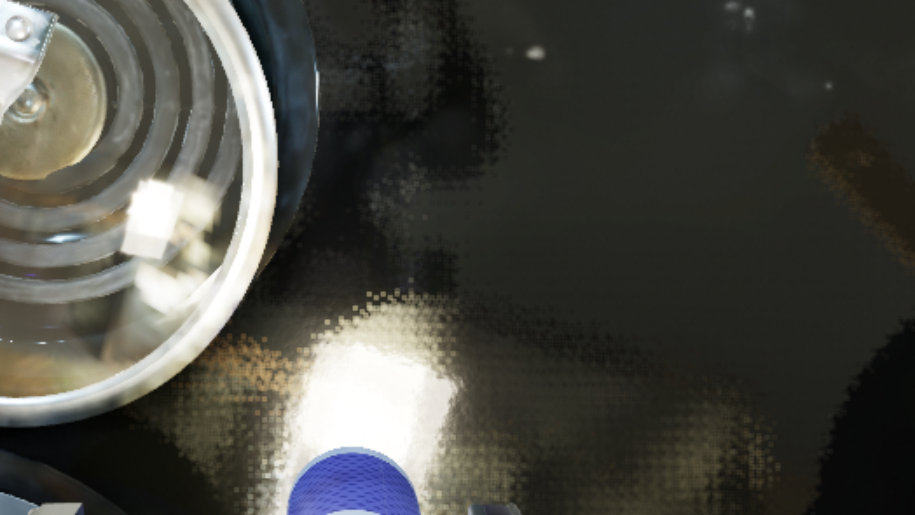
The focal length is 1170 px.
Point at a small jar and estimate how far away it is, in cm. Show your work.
Pixel: (381, 494)
Edge pixels: (286, 512), (420, 514)
Apparent size = √((420 − 286)² + (514 − 512)²) = 134 px
Real size ≈ 4.0 cm
Depth = focal length × real size / apparent size = 1170 × 4.0 / 134 = 34.9 cm
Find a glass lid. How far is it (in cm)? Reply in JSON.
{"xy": [70, 203], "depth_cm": 36.4}
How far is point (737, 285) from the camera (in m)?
0.387
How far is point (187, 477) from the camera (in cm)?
39.7
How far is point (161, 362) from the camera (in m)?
0.380
